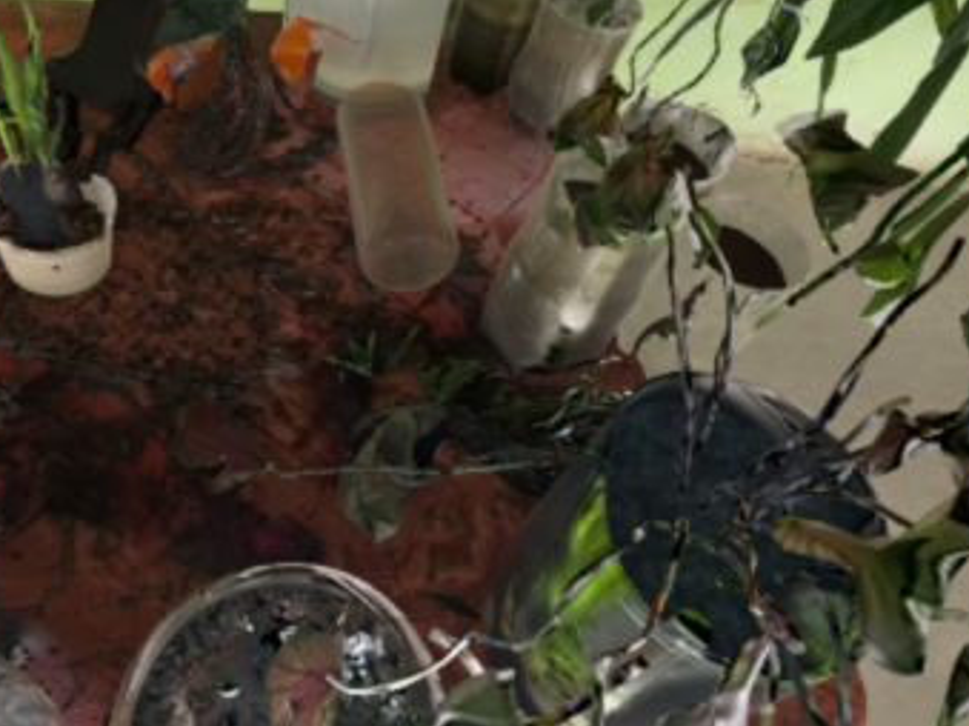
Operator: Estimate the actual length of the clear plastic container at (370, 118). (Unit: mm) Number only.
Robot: 203
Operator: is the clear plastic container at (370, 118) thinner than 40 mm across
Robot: No
